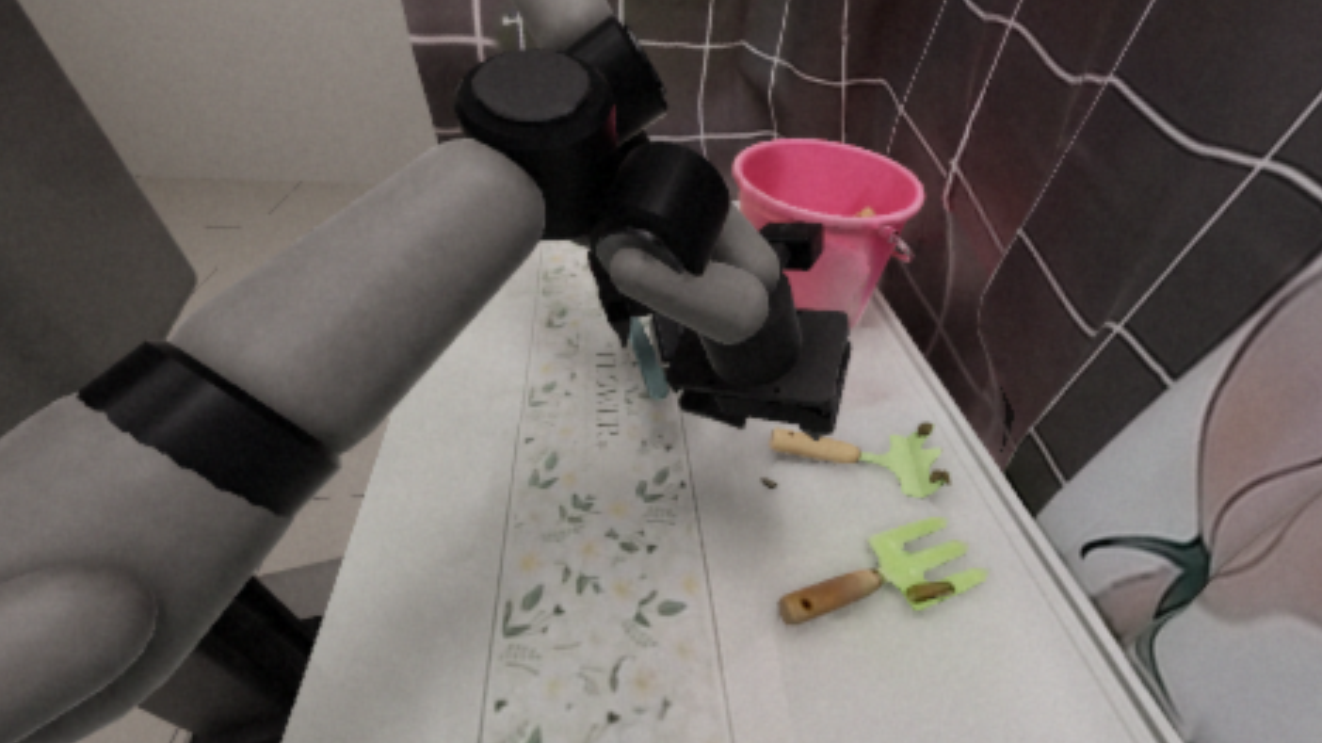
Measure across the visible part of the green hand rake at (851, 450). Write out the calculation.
Real span ≈ 15.2 cm
Endpoints: (771, 435), (929, 466)
Apparent span = sqrt((929 - 771)^2 + (466 - 435)^2) = 161 px
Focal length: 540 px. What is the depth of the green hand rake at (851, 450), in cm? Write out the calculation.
Depth = focal length * real span / apparent span = 540 * 15.2 / 161 = 51.0 cm
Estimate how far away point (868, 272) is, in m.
0.580
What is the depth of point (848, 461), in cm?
49.6
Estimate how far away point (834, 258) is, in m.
0.549
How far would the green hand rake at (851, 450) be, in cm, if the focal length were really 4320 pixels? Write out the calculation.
Depth = focal length * real span / apparent span = 4320 * 15.2 / 161 = 407.9 cm
